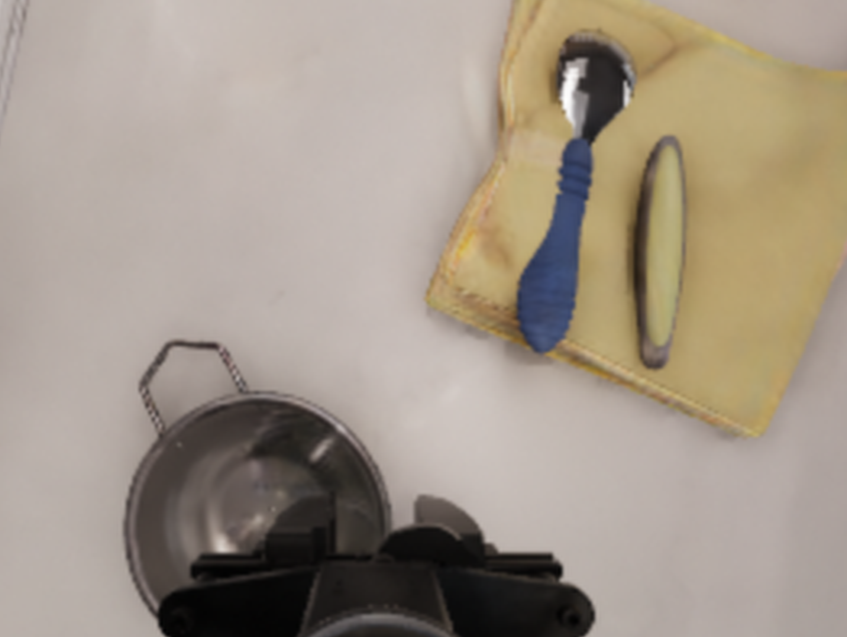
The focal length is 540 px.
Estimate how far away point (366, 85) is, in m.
0.234
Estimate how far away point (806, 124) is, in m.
0.216
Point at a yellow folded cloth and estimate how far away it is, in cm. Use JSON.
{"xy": [790, 185], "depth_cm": 22.0}
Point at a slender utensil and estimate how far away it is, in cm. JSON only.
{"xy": [657, 312], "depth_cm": 20.9}
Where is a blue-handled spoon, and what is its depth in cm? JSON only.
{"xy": [541, 308], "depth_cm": 20.1}
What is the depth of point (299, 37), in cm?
23.5
